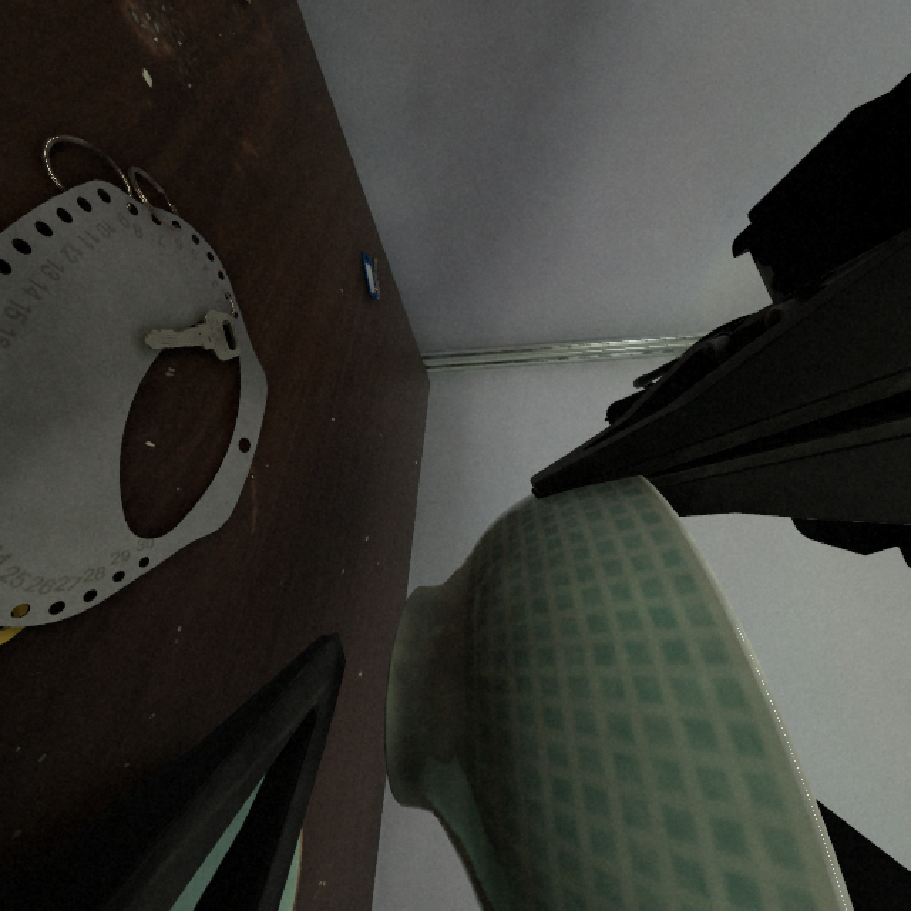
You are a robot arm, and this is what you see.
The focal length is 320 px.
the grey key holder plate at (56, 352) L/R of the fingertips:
left
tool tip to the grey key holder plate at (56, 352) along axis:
4 cm
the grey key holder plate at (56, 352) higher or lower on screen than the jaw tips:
higher
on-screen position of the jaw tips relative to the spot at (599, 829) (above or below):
above
